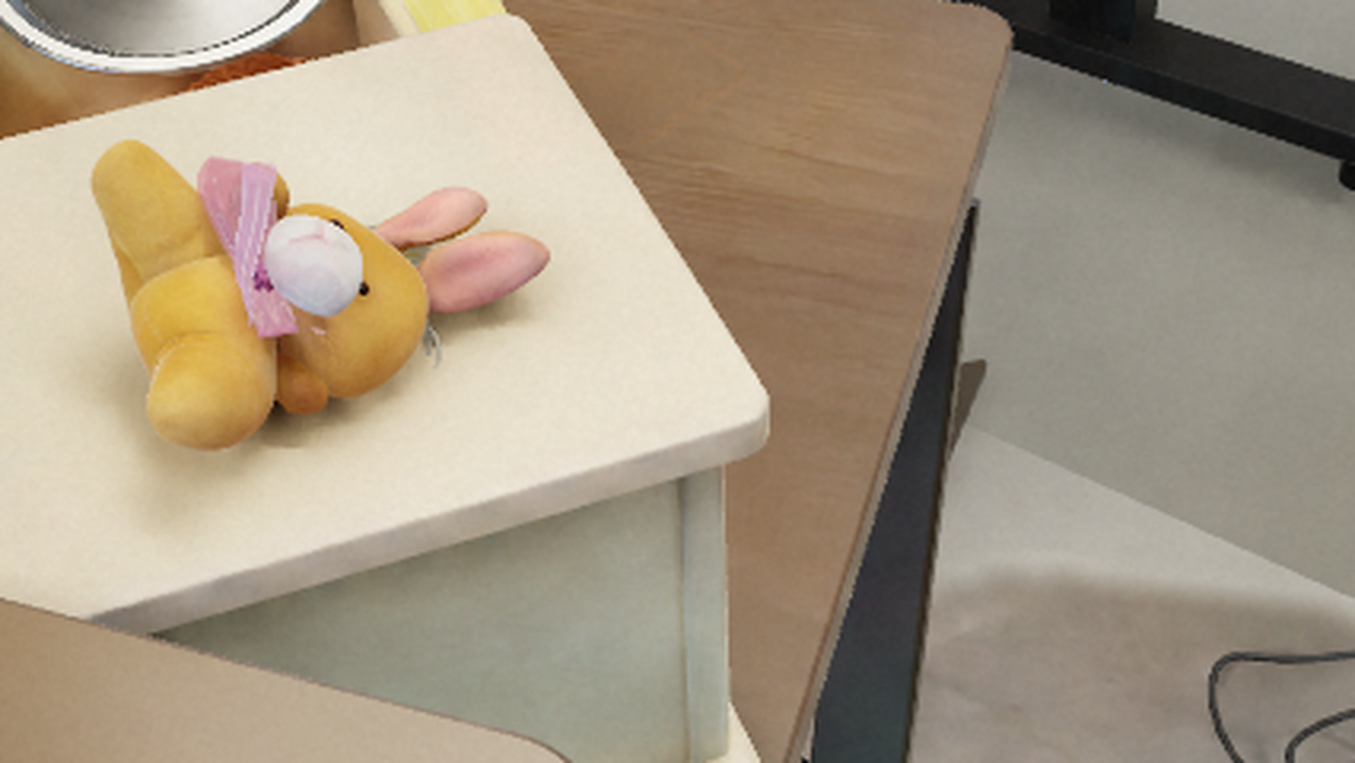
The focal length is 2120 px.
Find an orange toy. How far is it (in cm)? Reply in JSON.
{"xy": [208, 351], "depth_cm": 37.3}
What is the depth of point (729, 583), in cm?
50.2
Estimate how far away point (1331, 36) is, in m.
1.851
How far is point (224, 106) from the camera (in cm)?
47.9
